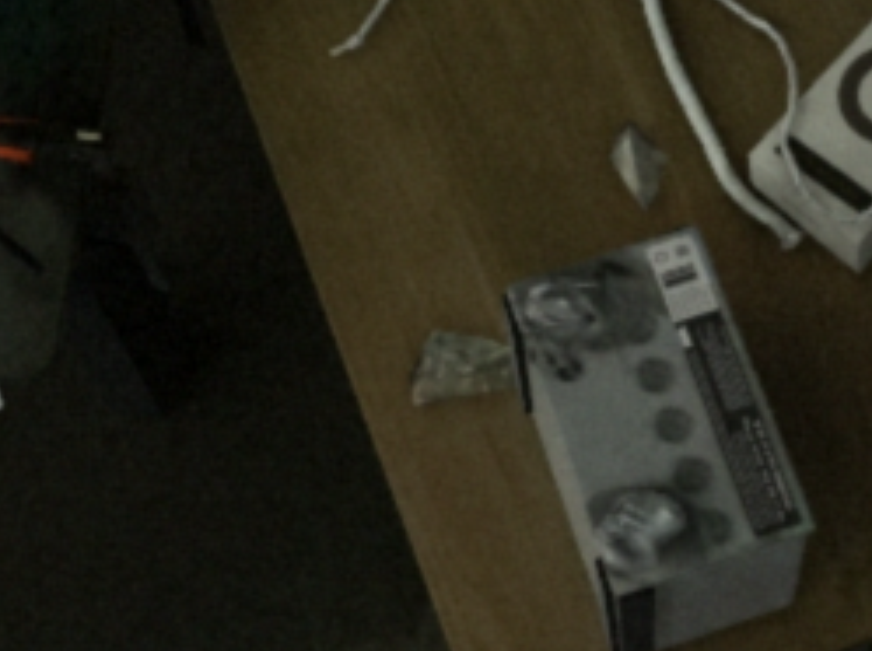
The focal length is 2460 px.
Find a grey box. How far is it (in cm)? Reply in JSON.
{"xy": [695, 442], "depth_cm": 162.5}
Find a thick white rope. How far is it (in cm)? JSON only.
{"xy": [656, 29], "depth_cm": 197.2}
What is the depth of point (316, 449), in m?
2.596
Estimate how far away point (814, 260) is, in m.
1.901
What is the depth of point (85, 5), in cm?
190.4
